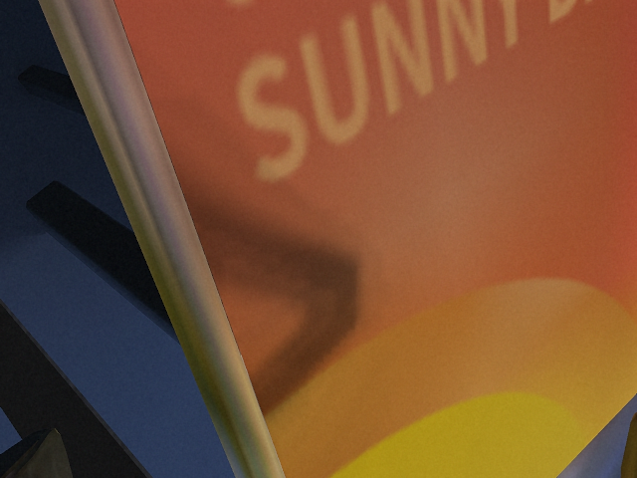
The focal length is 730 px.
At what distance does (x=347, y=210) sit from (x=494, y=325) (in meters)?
0.06

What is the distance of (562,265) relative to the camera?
0.561 feet

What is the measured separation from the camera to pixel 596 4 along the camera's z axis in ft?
0.48

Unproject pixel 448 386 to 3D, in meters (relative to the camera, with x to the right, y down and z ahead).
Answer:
(0.028, 0.032, 0.156)

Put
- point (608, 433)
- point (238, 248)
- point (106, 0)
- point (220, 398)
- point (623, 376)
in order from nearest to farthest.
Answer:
1. point (106, 0)
2. point (238, 248)
3. point (220, 398)
4. point (623, 376)
5. point (608, 433)

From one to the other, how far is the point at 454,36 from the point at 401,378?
66 millimetres

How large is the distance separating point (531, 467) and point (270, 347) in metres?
0.11

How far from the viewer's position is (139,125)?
3.96 inches

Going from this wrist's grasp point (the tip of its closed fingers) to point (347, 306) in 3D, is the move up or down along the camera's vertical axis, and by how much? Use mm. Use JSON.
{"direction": "up", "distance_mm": 19}

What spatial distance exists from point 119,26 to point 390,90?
4.6 centimetres

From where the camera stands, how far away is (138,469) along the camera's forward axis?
0.41m

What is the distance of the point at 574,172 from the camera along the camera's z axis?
0.529 ft

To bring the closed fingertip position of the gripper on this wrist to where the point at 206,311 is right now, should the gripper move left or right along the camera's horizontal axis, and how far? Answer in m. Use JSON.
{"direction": "left", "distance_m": 0.021}

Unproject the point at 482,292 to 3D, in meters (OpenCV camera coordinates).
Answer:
(0.034, 0.011, 0.153)

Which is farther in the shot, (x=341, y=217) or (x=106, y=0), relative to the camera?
(x=341, y=217)

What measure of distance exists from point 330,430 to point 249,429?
0.050 feet

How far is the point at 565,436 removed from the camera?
0.663ft

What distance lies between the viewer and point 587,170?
0.16m

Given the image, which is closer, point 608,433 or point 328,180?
point 328,180

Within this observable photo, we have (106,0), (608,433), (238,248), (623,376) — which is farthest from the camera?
(608,433)

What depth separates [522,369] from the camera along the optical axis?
174 mm

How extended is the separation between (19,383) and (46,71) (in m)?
0.42

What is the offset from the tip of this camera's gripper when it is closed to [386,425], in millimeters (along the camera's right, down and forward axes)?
(11, 7, 47)

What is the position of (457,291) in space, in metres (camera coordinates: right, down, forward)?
(0.028, 0.011, 0.147)

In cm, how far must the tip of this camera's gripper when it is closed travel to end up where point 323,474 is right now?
4.2

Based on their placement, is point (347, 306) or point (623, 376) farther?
point (623, 376)

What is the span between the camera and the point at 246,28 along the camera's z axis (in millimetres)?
97
